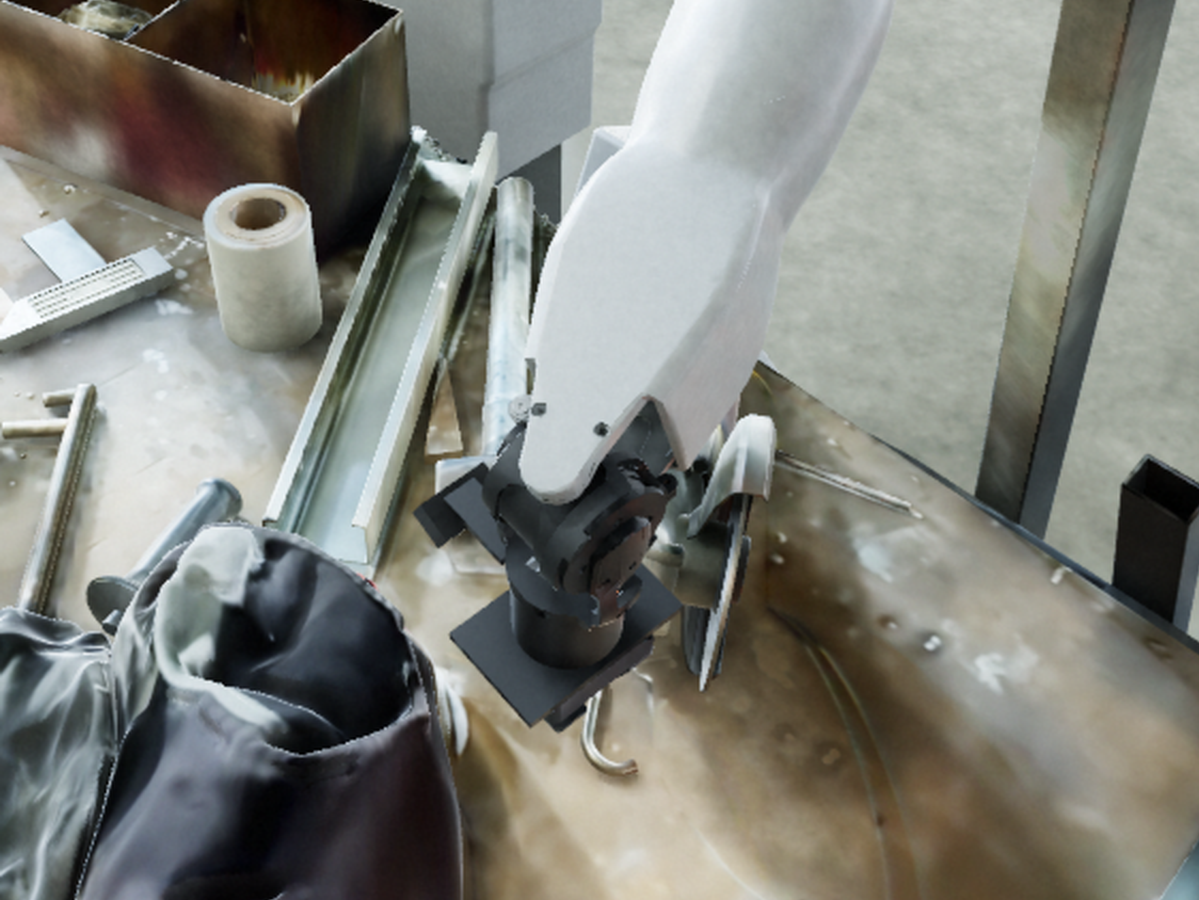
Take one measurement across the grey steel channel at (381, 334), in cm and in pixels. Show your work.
Actual span ≈ 7.6 cm
Endpoints: (341, 322), (439, 353)
Apparent span = √((439 - 341)² + (353 - 322)²) = 103 px
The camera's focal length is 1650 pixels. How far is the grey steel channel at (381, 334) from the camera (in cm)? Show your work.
Depth = focal length × actual span / apparent span = 1650 × 7.6 / 103 = 121.7 cm
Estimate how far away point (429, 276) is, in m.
1.339
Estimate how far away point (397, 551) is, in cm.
114.1
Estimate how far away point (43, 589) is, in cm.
108.7
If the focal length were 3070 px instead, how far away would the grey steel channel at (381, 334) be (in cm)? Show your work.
Depth = focal length × actual span / apparent span = 3070 × 7.6 / 103 = 226.5 cm
